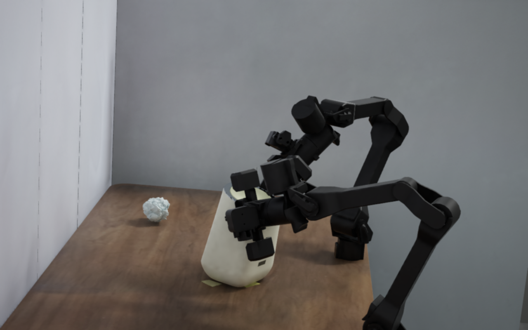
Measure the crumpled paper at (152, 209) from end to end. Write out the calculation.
True size ≈ 6.2 cm
Opposite edges: (143, 209), (167, 209)
Size in pixels = 167 - 143 = 24 px
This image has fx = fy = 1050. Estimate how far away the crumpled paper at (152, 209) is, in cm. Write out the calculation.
Distance = focal length * true size / size in pixels = 1050 * 6.2 / 24 = 271.2 cm
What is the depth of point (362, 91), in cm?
297.1
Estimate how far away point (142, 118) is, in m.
3.028
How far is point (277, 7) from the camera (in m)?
2.923
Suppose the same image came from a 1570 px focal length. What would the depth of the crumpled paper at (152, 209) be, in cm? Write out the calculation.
Distance = focal length * true size / size in pixels = 1570 * 6.2 / 24 = 405.6 cm
